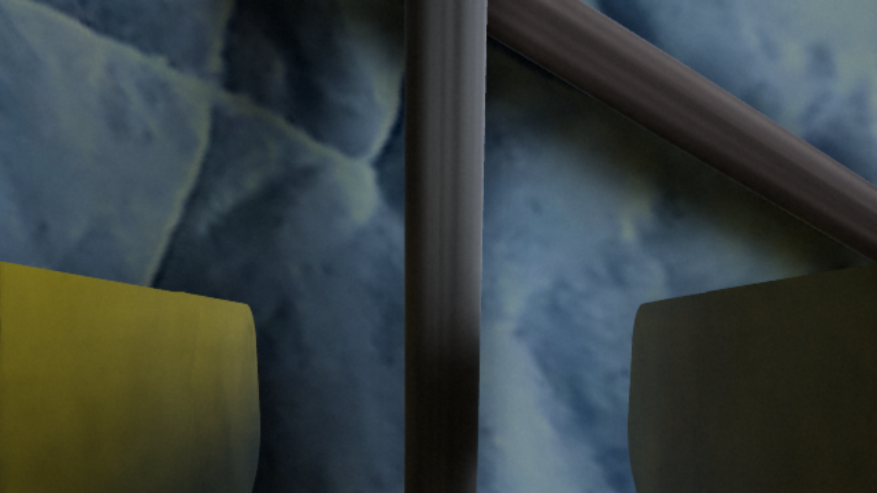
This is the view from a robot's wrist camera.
How far must the fingertips go to be at the wooden chopstick at (685, 111) (centimeters)?

~3.2 cm

Measured only along the gripper's pointing direction, how far away from the fingertips is point (876, 251) (centimeters)?

~0.6 cm

With depth held fixed, what translation aligns the gripper with point (613, 96) (centimeters)?

Right: 1.5 cm / up: 2.4 cm

